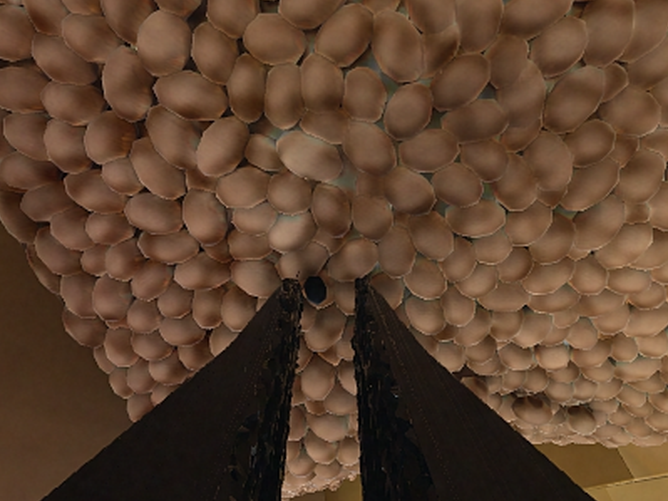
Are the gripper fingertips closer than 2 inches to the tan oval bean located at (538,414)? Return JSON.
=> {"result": false}
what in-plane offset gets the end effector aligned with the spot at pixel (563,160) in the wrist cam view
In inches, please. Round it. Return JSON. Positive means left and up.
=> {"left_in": -2, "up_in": 1}
